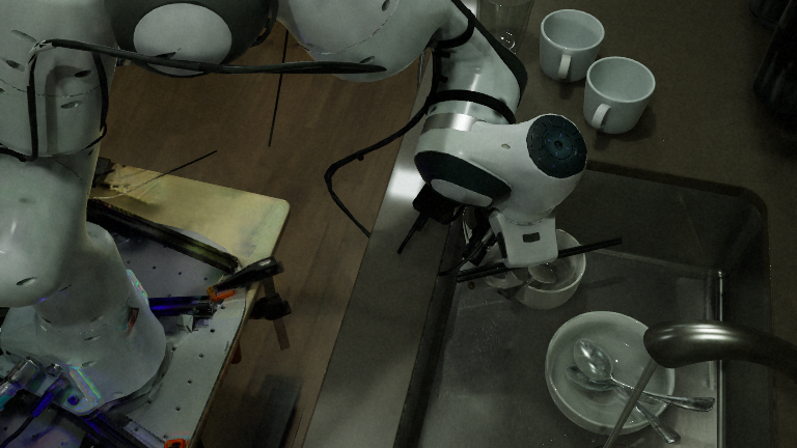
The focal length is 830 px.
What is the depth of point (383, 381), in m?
0.919
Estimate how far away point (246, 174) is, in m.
2.311
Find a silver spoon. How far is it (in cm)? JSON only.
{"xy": [705, 402], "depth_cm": 101.2}
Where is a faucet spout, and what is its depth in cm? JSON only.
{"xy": [671, 339], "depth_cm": 76.6}
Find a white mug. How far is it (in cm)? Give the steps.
Location: (568, 28)
Edges: (572, 9), (572, 81)
Size in pixels = 81 − 9 = 72 px
Physical size ≈ 10.5 cm
Distance = focal length × physical size / size in pixels = 830 × 10.5 / 72 = 121.0 cm
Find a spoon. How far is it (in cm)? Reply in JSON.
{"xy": [657, 422], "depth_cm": 102.0}
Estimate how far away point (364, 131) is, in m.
2.420
